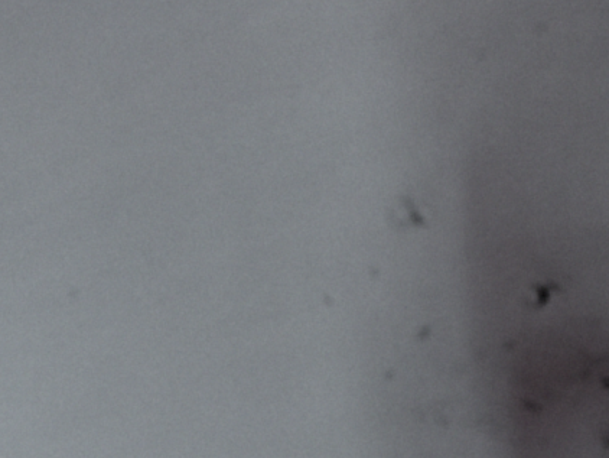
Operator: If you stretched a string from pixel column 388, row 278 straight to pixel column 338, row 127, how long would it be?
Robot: 1.6 cm
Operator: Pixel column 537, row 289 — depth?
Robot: 12.4 cm
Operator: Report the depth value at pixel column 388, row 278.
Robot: 12.5 cm
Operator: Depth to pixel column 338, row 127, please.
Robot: 12.3 cm
